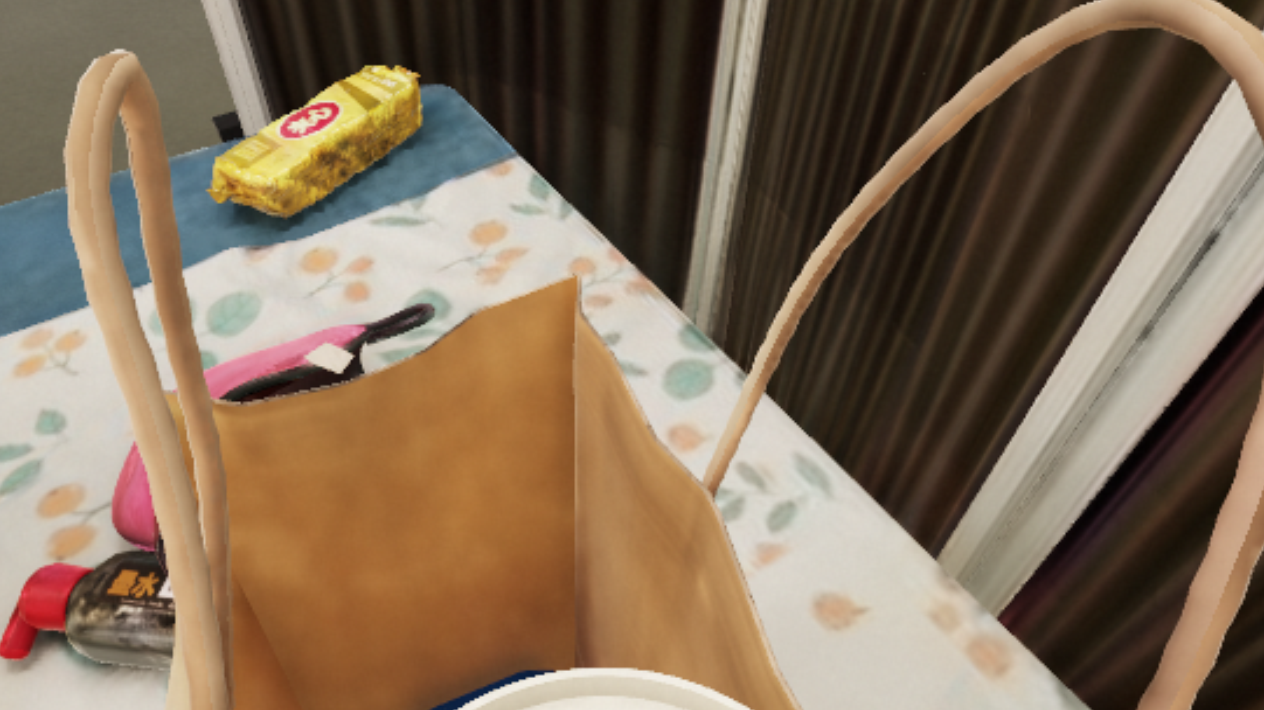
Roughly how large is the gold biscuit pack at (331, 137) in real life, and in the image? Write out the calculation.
Real span ~ 17.1 cm
Endpoints: (232, 200), (417, 85)
Apparent span = sqrt((417 - 232)**2 + (200 - 85)**2) = 218 px
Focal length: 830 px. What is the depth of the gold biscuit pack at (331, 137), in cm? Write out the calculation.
Depth = focal length * real span / apparent span = 830 * 17.1 / 218 = 65.1 cm
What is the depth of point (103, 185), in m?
0.081
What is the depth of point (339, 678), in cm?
28.9
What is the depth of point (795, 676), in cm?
38.2
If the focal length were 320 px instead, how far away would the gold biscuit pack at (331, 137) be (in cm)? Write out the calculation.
Depth = focal length * real span / apparent span = 320 * 17.1 / 218 = 25.1 cm
